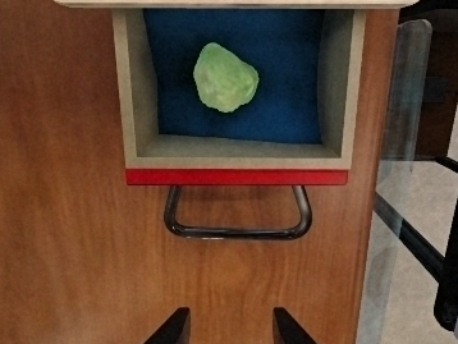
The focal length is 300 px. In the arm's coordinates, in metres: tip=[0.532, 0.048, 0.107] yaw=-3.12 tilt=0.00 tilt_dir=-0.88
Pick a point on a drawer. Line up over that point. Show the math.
Drawer: at (216, 157)
Where the gripper would land: (234, 175)
Offset right in the image ≈ -0.009 m
Offset up in the image ≈ 0.044 m
Image right, in the arm's axes = (cos(yaw), sin(yaw)) = (cos(-3.12), sin(-3.12)) = (-1.000, -0.022)
Image up, in the arm's axes = (-sin(yaw), cos(yaw)) = (0.022, -1.000)
Move = offset right × image right + offset up × image up = -0.009 × (-1.000, -0.022) + 0.044 × (0.022, -1.000) = (0.010, -0.044) m
Goal = tip + move = (0.532, 0.048) + (0.010, -0.044) = (0.542, 0.004) m
Length of the move = √(0.010² + (-0.044)²) = 0.045 m
Already lined up (within 0.02 m)? 0.045 ≥ 0.02, so no
